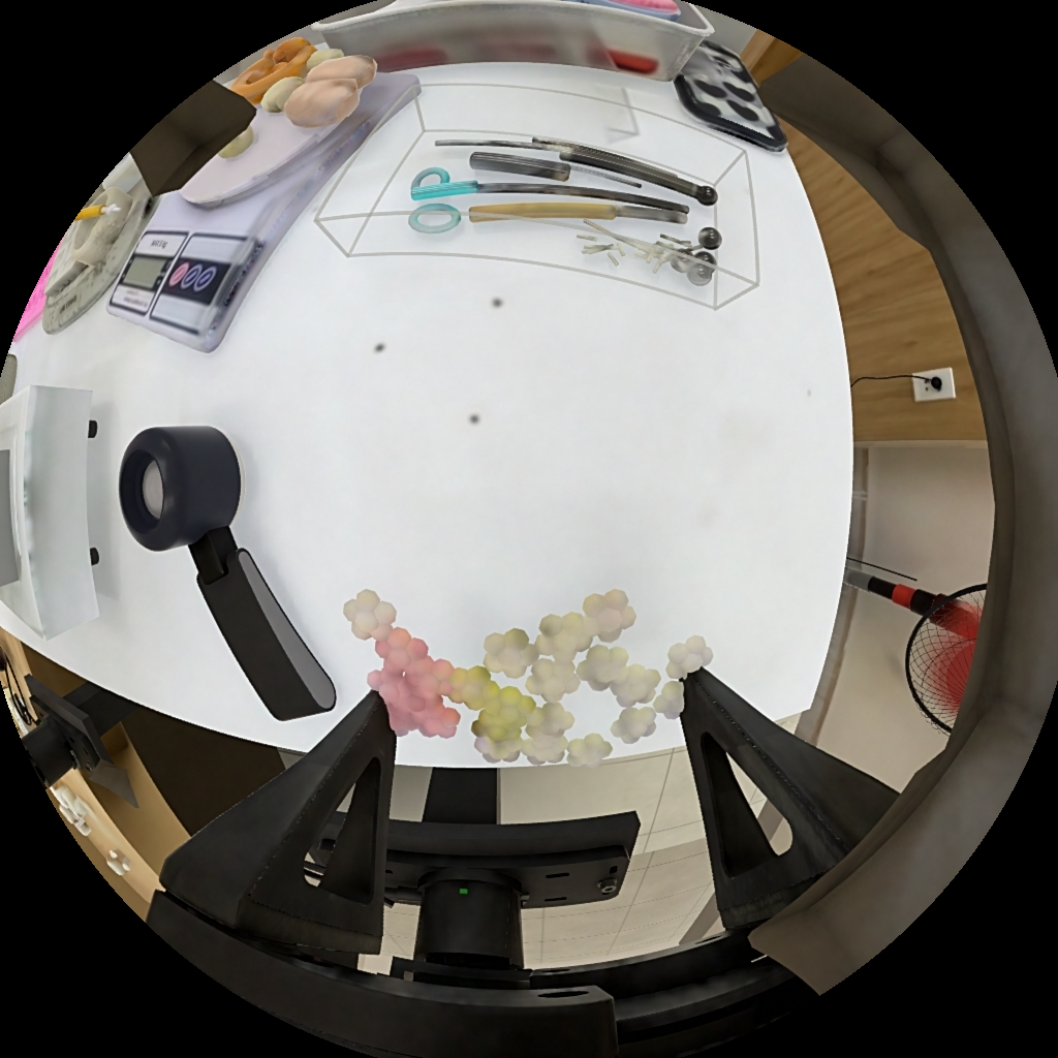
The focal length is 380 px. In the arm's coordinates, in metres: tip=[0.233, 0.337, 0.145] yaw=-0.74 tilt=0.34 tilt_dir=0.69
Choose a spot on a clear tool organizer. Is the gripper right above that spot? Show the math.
Clear tool organizer: at (636, 124)
Spot straight below the gripper: (524, 612)
Offset right in the picture ≈ 0.062 m
Offset up in the picture ≈ 0.232 m
Picture right, in the arm's axes = (cos(yaw), sin(yaw)) = (cos(-0.74), sin(-0.74)) = (0.738, -0.674)
Picture up, in the arm's axes = (-sin(yaw), cos(yaw)) = (0.674, 0.738)
Move = offset right × picture right + offset up × picture up = 0.062 × (0.738, -0.674) + 0.232 × (0.674, 0.738) = (0.202, 0.129) m
Goal = tip + move = (0.233, 0.337) + (0.202, 0.129) = (0.435, 0.466) m
Distance to move = √(0.202² + 0.129²) = 0.240 m
Lined up (within 0.02 m)? 0.240 ≥ 0.02, so no
